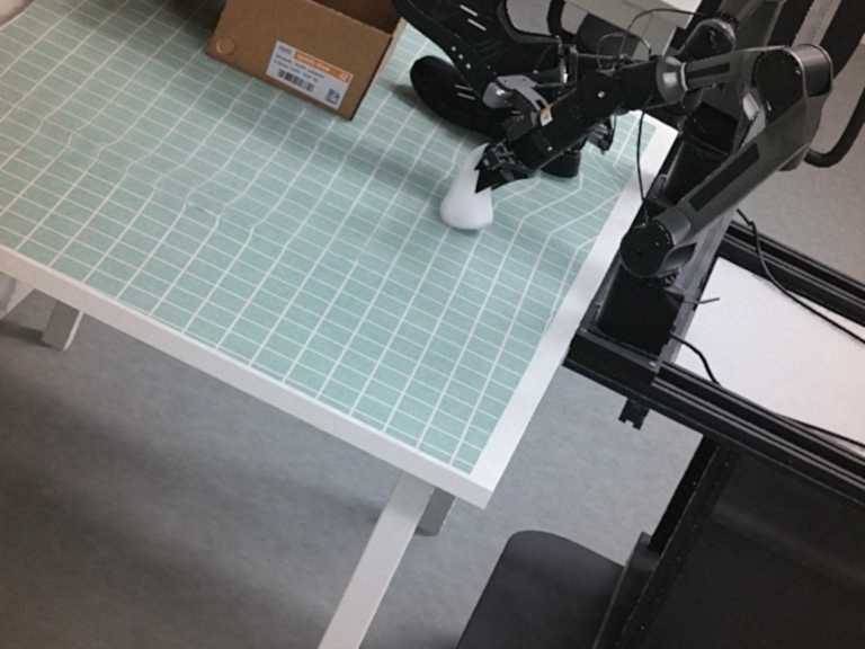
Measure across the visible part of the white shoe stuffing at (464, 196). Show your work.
True span ≈ 8.6 cm
Endpoints: (463, 160), (466, 228)
Span in pixels = √((466 - 463)² + (228 - 160)²) = 68 px
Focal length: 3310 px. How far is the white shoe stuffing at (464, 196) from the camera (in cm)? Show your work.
Distance = focal length · true span / span in pixels = 3310 · 8.6 / 68 = 418.6 cm
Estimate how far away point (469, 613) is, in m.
4.949
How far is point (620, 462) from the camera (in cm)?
565.7
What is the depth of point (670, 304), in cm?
404.6
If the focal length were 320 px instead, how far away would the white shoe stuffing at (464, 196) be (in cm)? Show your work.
Distance = focal length · true span / span in pixels = 320 · 8.6 / 68 = 40.5 cm
